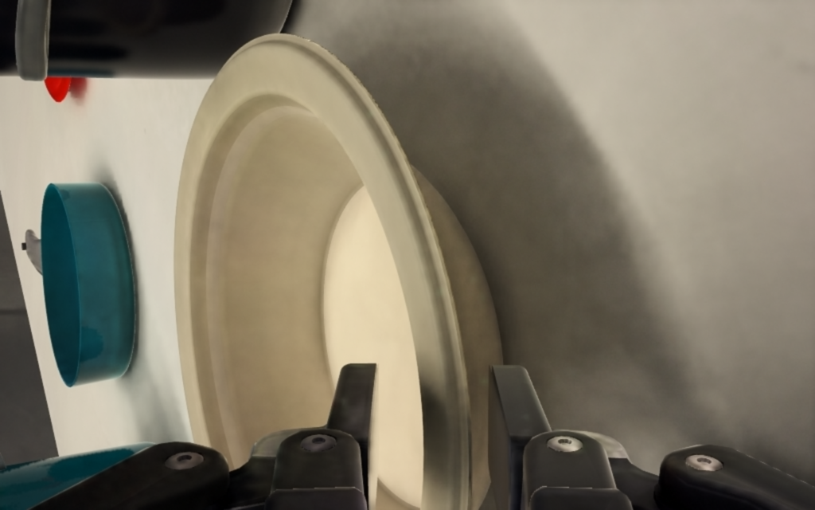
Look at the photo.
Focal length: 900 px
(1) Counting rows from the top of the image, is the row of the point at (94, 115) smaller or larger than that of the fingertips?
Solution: smaller
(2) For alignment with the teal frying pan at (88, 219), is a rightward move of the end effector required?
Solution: no
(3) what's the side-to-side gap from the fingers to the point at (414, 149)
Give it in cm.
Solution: left: 0.3 cm
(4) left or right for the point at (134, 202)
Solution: left
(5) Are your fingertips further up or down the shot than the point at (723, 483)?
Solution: up
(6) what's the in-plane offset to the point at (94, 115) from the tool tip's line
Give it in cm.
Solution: left: 18.3 cm, then up: 3.5 cm
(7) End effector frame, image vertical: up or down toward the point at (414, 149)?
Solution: up
